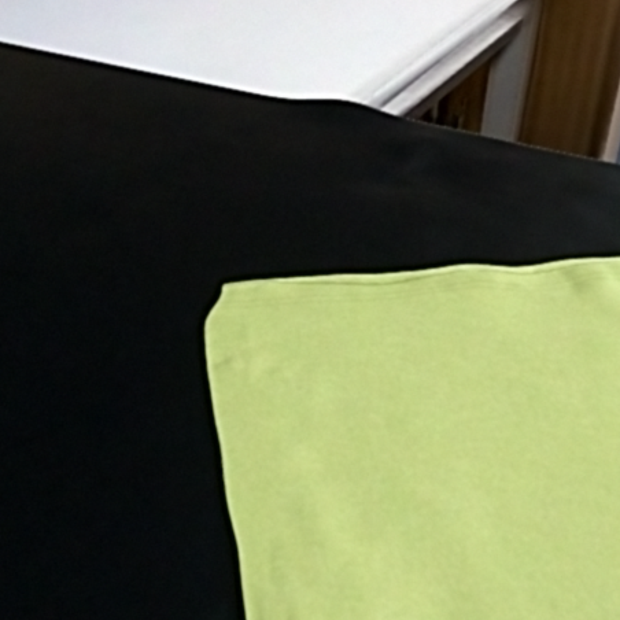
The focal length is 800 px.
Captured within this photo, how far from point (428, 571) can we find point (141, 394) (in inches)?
5.06

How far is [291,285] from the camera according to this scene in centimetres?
35.8

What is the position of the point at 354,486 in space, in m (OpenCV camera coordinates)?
(0.015, 0.057, 0.256)

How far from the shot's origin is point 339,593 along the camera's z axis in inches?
8.62

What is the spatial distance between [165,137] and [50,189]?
0.09 meters

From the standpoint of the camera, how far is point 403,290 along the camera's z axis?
0.35 meters

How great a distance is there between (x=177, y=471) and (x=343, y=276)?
13.4 centimetres

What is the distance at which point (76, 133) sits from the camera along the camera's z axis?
505mm

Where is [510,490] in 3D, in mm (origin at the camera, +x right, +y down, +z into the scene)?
(65, 59, 255)

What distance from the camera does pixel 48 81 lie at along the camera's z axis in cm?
58.0

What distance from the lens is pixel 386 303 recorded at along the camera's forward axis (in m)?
0.35

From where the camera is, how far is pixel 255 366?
30.8 cm

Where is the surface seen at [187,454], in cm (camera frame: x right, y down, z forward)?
(-4.2, 5.0, 27.2)

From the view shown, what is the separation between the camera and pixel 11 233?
40.1cm

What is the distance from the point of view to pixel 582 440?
274 millimetres

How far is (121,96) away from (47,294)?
0.24 metres

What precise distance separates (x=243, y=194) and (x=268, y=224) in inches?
1.43
